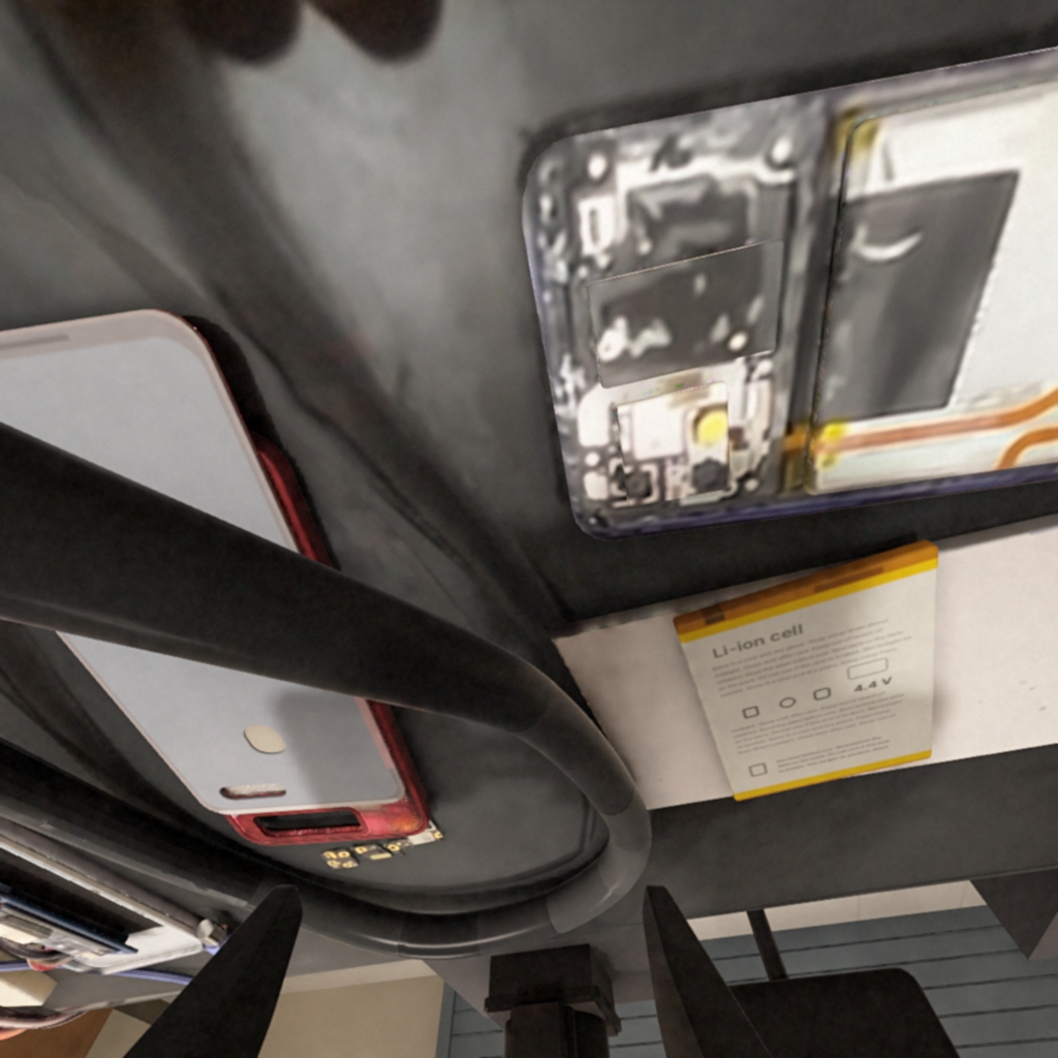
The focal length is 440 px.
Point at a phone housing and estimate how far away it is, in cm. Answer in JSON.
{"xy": [784, 346], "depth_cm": 8.7}
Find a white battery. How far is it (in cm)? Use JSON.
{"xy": [823, 679], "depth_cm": 12.6}
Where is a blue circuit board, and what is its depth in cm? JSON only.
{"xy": [57, 941], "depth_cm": 20.5}
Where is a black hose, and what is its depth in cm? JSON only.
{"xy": [131, 542], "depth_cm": 4.1}
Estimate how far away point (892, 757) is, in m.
0.14
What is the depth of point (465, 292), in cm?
8.7
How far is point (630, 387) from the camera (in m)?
0.09
